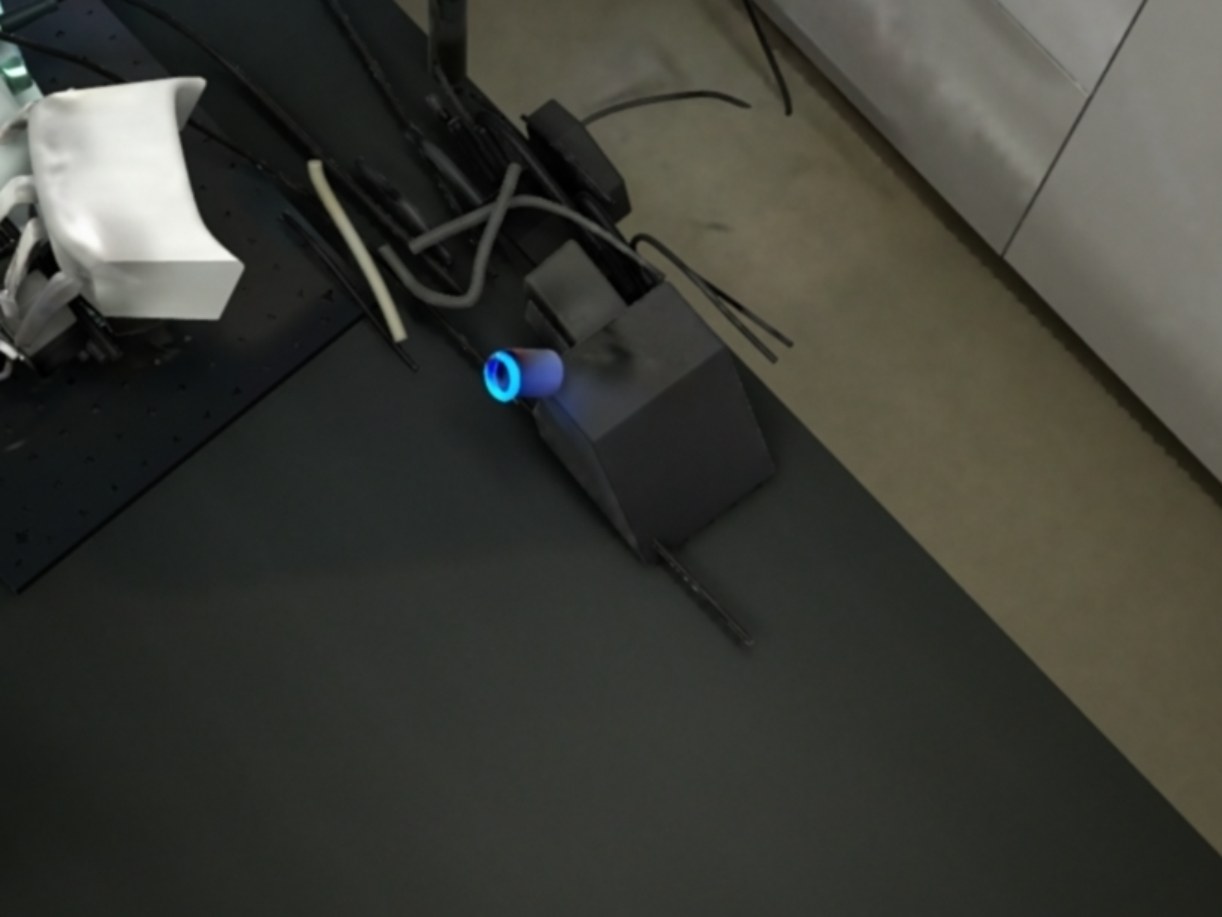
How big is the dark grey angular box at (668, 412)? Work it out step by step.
Actual span: about 13.4 cm
Endpoints: (578, 481), (733, 364)
Apparent span = sqrt((733 - 578)^2 + (481 - 364)^2) = 194 px
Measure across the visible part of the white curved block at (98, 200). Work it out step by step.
Actual span: about 15.2 cm
Endpoints: (85, 90), (116, 335)
Apparent span = sqrt((116 - 85)^2 + (335 - 90)^2) = 247 px
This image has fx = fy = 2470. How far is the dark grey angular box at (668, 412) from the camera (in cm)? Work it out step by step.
Depth = focal length * actual span / apparent span = 2470 * 13.4 / 194 = 170.6 cm
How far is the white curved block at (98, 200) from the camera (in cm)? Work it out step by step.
Depth = focal length * actual span / apparent span = 2470 * 15.2 / 247 = 152.0 cm
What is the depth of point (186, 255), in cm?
148.4
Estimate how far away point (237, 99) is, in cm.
171.3
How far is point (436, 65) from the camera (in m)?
1.651
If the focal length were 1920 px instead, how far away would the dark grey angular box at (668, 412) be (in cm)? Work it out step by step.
Depth = focal length * actual span / apparent span = 1920 * 13.4 / 194 = 132.6 cm
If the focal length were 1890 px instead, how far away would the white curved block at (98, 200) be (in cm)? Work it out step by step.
Depth = focal length * actual span / apparent span = 1890 * 15.2 / 247 = 116.3 cm
